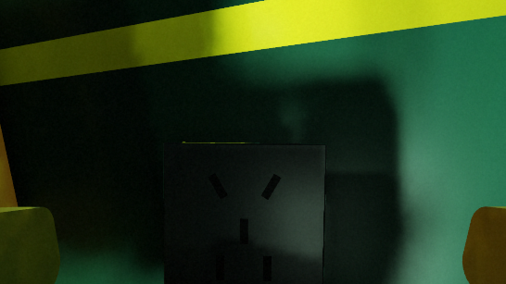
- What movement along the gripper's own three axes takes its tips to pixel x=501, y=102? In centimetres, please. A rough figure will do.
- 8 cm right, 2 cm up, 6 cm forward
